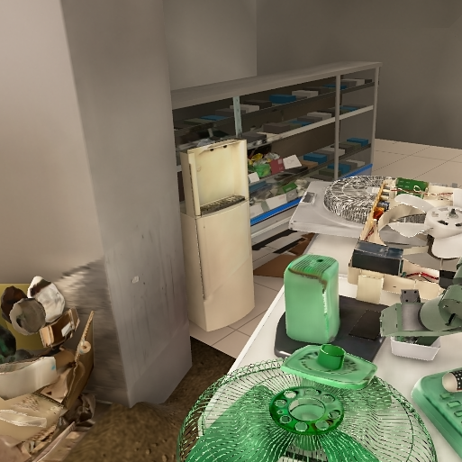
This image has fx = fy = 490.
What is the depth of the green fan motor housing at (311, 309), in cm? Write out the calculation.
True size ≈ 16.9 cm
Opposite edges: (310, 254), (312, 342)
Size in the image = √((312 − 310)² + (342 − 254)²) = 88 px
Distance from the camera = focal length × true size ÷ size in the image = 490 × 16.9 ÷ 88 = 94.1 cm
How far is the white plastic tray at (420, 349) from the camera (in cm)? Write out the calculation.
True size ≈ 8.1 cm
Opposite edges: (391, 348), (439, 348)
Size in the image = 439 − 391 = 48 px
Distance from the camera = focal length × true size ÷ size in the image = 490 × 8.1 ÷ 48 = 82.7 cm
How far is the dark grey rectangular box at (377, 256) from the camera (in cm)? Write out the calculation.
True size ≈ 10.4 cm
Opposite edges: (353, 252), (403, 262)
Size in the image = √((403 − 353)² + (262 − 252)²) = 51 px
Distance from the camera = focal length × true size ÷ size in the image = 490 × 10.4 ÷ 51 = 99.9 cm
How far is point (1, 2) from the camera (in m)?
1.077
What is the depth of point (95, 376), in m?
1.548
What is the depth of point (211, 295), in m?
2.065
